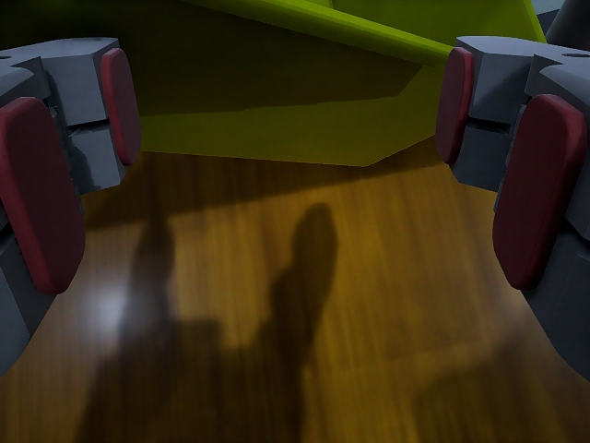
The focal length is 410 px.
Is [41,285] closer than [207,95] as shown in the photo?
Yes

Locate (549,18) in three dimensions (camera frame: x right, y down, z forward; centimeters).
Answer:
(60.8, -48.3, 98.2)

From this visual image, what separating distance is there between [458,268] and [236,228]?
0.573ft

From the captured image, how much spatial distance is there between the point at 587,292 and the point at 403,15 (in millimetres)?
290

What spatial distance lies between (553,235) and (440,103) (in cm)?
8.5

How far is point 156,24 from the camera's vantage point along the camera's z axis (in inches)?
5.30

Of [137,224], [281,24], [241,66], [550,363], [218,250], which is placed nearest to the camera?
[281,24]

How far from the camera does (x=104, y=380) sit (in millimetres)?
339

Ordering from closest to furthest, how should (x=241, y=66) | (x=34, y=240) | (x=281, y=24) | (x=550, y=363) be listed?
(x=34, y=240), (x=281, y=24), (x=241, y=66), (x=550, y=363)

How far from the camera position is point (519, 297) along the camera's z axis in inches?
11.14

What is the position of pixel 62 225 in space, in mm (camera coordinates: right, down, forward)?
(-41, 1, 72)

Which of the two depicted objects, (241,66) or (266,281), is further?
(266,281)

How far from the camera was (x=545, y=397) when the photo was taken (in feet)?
0.877

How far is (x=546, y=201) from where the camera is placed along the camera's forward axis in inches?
2.38

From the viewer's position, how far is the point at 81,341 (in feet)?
1.154

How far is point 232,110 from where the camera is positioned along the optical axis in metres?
0.200

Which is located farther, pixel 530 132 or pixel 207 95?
pixel 207 95

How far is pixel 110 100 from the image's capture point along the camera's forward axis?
0.107 m

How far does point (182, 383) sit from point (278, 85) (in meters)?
0.249

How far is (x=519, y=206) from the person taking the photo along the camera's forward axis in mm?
70

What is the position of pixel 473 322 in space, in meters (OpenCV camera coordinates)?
(0.124, 0.070, 0.286)

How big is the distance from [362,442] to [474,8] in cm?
29.2

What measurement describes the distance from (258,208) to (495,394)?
217mm
